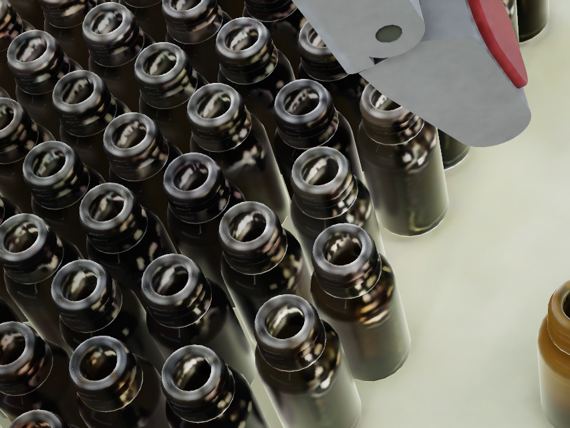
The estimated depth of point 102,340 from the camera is 33.6 cm.
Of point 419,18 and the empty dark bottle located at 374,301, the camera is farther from the empty dark bottle located at 374,301.
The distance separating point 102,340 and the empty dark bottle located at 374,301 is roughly 7.2 cm.
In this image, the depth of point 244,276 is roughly 35.6 cm.
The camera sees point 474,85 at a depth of 30.5 cm.
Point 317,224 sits 36.1 cm from the camera.
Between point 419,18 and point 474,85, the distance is 3.2 cm.
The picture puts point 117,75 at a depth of 40.6 cm.
